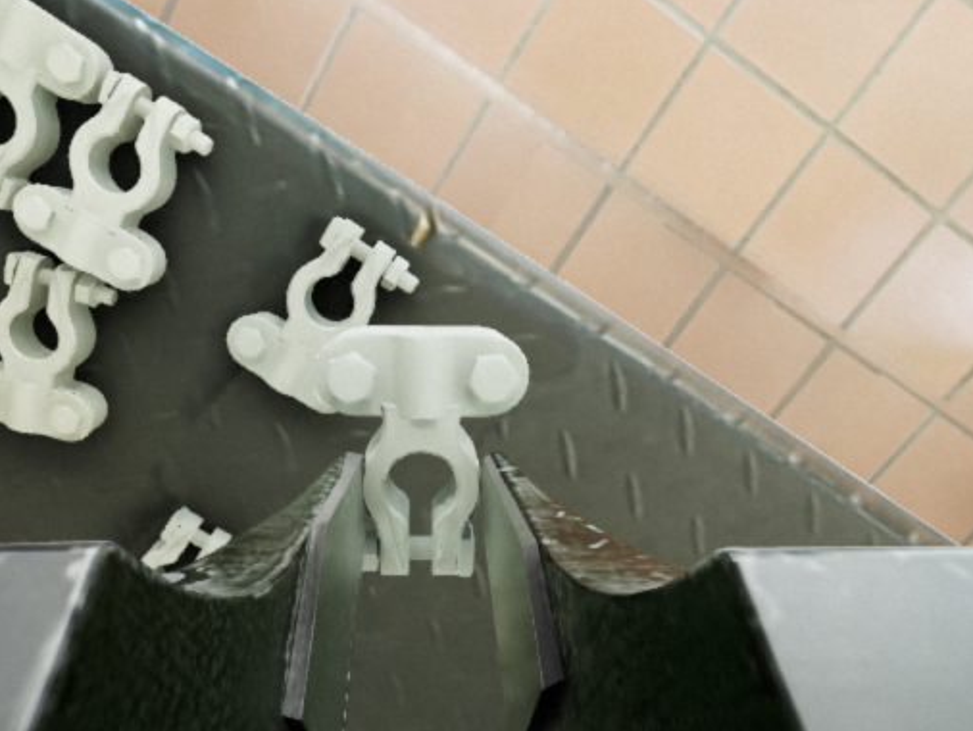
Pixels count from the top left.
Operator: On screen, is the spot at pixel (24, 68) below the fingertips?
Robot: no
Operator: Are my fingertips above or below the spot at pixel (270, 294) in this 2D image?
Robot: below
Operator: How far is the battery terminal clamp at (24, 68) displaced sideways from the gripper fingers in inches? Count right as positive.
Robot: -4.7
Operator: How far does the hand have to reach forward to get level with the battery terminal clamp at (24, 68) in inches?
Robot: 4.5
